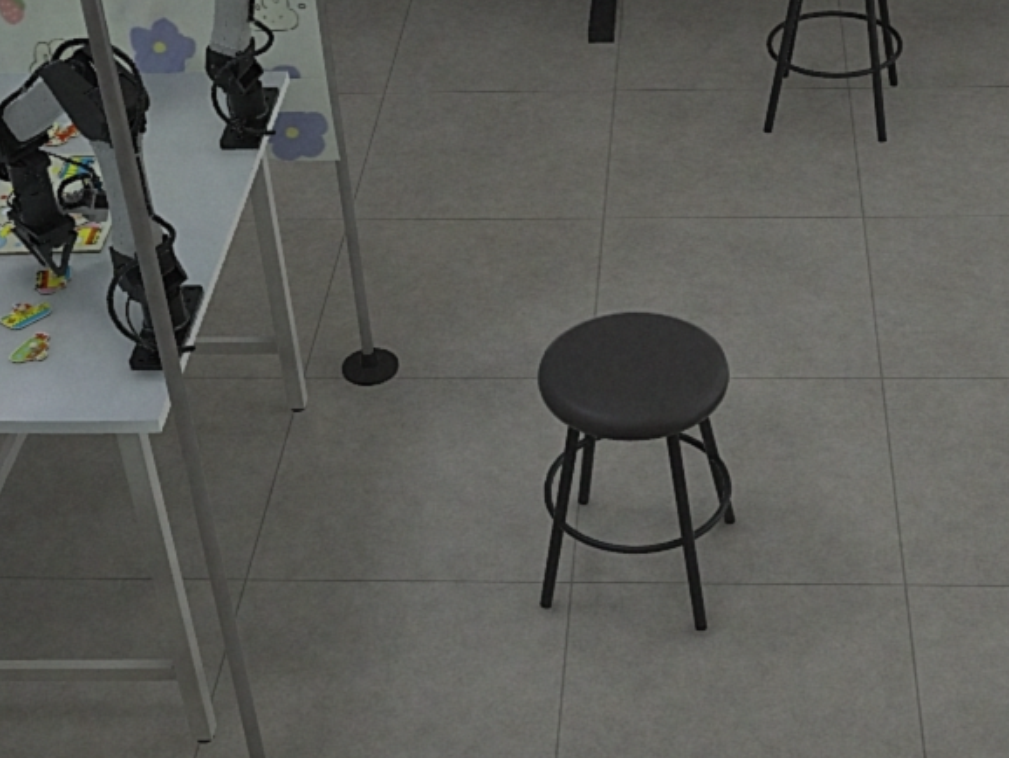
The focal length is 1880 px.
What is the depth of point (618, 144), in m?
4.63
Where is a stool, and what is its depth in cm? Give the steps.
Pixel: (648, 376)
Endpoints: (548, 471), (727, 470)
Apparent span = sqrt((727 - 548)**2 + (471 - 470)**2) = 179 px
Actual span ~ 32.1 cm
Depth = focal length * actual span / apparent span = 1880 * 32.1 / 179 = 337.1 cm
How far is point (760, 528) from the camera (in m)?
3.50
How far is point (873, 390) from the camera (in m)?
3.82
